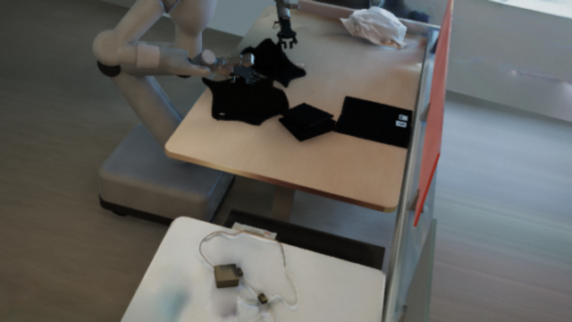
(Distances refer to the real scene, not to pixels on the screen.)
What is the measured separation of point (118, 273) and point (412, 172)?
140.0 centimetres

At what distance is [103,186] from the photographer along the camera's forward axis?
2.940m

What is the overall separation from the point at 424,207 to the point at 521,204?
1.613m

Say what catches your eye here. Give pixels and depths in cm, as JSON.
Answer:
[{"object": "folded black towel", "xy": [293, 127], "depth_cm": 248.9}, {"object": "black cloth", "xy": [372, 120], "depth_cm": 266.5}, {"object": "white bag", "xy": [377, 19], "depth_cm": 325.3}, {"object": "power adapter", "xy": [224, 278], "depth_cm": 180.8}]

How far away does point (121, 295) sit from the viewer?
2.696m

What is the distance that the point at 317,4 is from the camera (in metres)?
3.464

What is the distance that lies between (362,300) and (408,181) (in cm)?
61.2

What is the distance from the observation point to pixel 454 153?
385.9 centimetres

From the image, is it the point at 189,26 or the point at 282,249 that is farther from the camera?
the point at 189,26

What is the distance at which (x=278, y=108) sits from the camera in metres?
2.607

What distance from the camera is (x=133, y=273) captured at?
2.803 m

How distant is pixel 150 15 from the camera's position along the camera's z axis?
2.246 m

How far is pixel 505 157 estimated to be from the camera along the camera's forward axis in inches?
152.87

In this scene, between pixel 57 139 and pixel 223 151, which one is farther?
pixel 57 139

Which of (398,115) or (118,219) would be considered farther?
(118,219)

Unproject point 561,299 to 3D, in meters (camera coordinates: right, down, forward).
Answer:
(1.327, 0.665, 2.970)

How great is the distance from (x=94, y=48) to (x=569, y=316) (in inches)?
94.76

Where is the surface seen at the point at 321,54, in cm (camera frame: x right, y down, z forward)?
(17.8, -53.9, 311.4)
